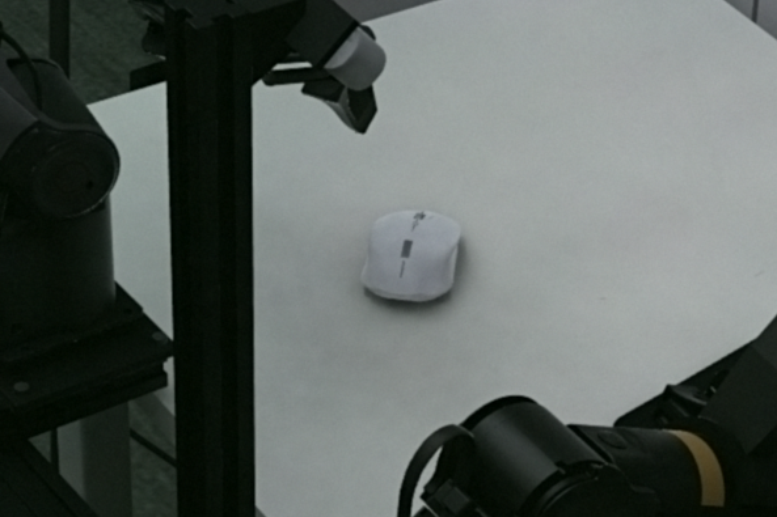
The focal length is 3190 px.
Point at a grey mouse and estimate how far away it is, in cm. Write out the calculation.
Location: (410, 270)
Edges: (368, 248), (455, 262)
Span in the image = sqrt((455 - 368)^2 + (262 - 248)^2) = 88 px
Real span: about 5.9 cm
Distance from the camera = focal length * real span / span in the image = 3190 * 5.9 / 88 = 213.9 cm
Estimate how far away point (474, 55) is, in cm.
234.1
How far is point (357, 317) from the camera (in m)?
2.07
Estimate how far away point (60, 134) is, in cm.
183.1
